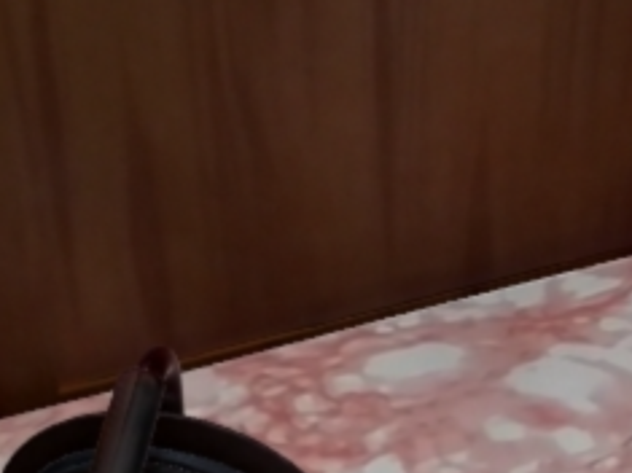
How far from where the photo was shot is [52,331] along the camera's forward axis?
134.6 centimetres

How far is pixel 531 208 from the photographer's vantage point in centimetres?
143.6

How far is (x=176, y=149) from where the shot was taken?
127.4 cm

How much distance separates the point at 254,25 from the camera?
4.015 feet

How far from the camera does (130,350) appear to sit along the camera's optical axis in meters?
1.39

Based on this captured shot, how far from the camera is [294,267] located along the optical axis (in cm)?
139.0

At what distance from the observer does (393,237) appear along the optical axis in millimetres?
1406

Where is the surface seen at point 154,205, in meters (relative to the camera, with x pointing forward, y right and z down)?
(1.301, -0.128, -0.025)

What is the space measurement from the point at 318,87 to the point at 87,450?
16.23 inches

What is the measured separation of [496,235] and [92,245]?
36.4 cm

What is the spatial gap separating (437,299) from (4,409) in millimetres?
392

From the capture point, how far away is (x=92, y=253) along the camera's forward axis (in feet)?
4.30

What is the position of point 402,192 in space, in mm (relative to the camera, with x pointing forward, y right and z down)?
(1377, 73, -37)

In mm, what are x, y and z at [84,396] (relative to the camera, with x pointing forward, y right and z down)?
(1402, -198, 137)

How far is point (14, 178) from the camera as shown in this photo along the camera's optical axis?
4.066 ft
